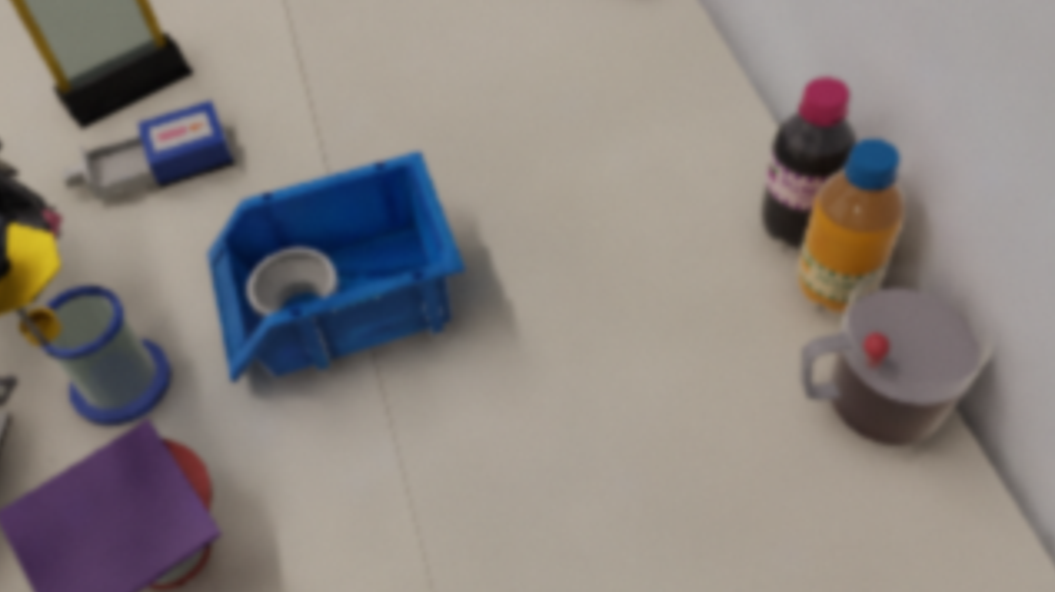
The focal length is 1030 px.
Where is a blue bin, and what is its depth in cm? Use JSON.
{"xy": [374, 207], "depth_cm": 81.4}
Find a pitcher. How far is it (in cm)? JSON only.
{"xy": [910, 394], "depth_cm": 66.0}
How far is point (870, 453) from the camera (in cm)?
72.5
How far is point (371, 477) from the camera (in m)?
0.71
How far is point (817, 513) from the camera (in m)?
0.70
